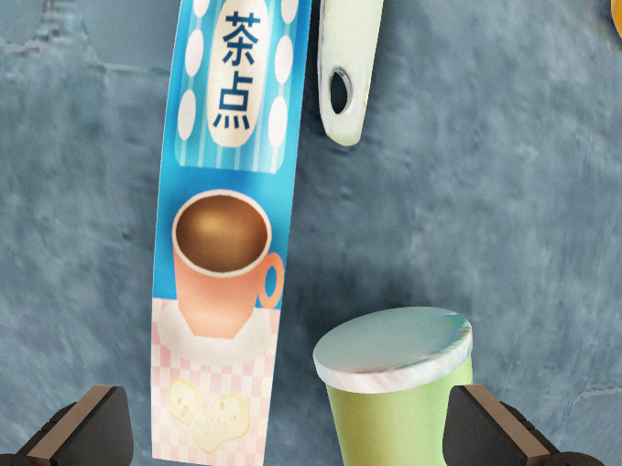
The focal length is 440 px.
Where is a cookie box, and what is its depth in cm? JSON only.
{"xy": [265, 31], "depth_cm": 14.9}
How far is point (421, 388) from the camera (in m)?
0.158
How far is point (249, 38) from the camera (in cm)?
14.9
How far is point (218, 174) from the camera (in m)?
0.160
